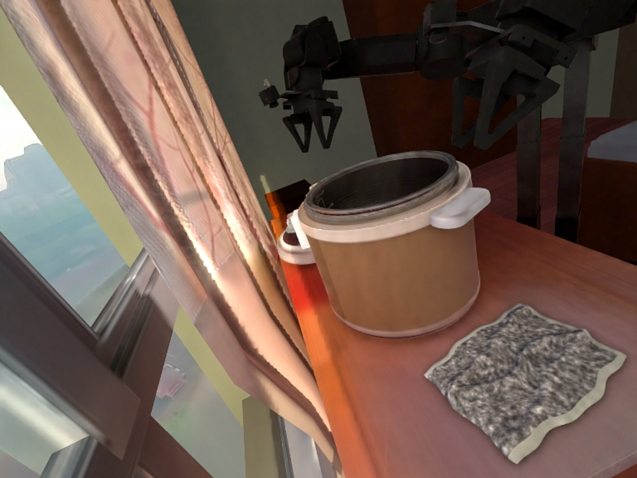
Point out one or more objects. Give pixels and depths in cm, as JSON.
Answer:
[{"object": "pot", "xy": [370, 182], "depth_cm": 59.8}, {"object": "grey cloth", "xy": [498, 392], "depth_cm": 35.4}]

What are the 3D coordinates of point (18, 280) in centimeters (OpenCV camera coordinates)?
(-25.4, 3.5, 25.1)

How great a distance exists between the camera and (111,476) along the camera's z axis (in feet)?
0.832

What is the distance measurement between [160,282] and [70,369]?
24.5cm

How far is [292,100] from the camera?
572mm

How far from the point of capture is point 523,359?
1.222 ft

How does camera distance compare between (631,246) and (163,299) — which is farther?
(631,246)

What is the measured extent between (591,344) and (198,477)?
51.7 centimetres

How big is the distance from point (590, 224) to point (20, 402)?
6.604 feet

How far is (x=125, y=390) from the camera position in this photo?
0.313 m

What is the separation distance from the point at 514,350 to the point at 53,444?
1.646 feet

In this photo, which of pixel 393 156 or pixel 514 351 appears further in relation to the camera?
pixel 393 156

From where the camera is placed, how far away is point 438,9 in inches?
11.49

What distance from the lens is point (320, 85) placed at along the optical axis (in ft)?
1.844

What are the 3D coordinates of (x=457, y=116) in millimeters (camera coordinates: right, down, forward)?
(169, -148, 360)

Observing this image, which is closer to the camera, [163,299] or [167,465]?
[167,465]

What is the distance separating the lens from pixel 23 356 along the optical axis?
22.7cm

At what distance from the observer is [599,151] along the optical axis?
4.402 ft
